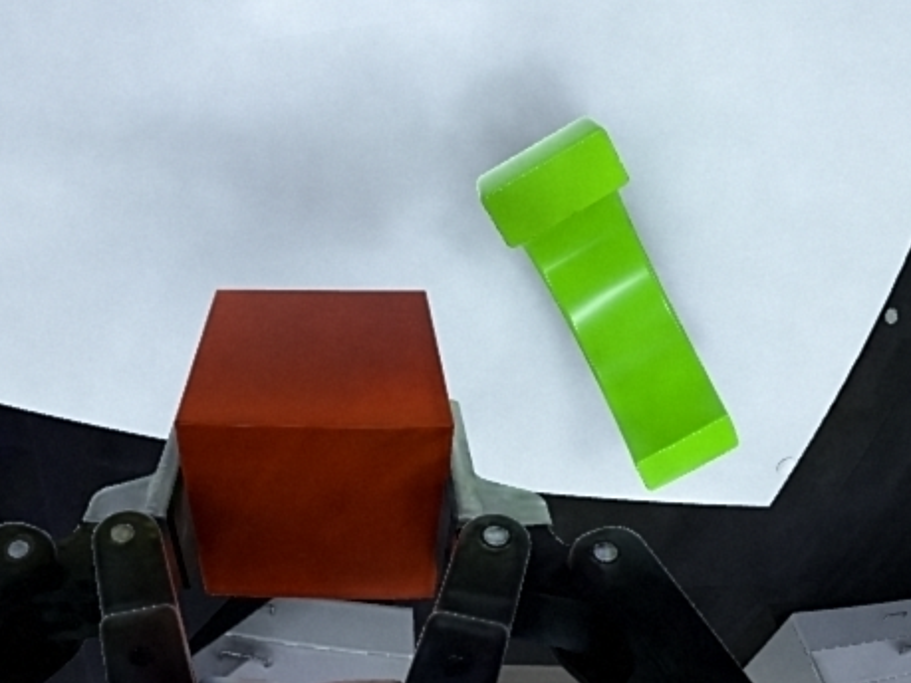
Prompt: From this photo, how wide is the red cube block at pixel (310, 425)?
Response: The breadth of the red cube block at pixel (310, 425) is about 0.050 m.

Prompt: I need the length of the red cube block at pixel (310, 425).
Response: A ruler laid along the red cube block at pixel (310, 425) would read about 0.070 m.

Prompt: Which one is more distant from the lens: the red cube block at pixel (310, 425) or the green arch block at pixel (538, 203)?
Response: Depth comparison of the red cube block at pixel (310, 425) and the green arch block at pixel (538, 203): the farther is the green arch block.

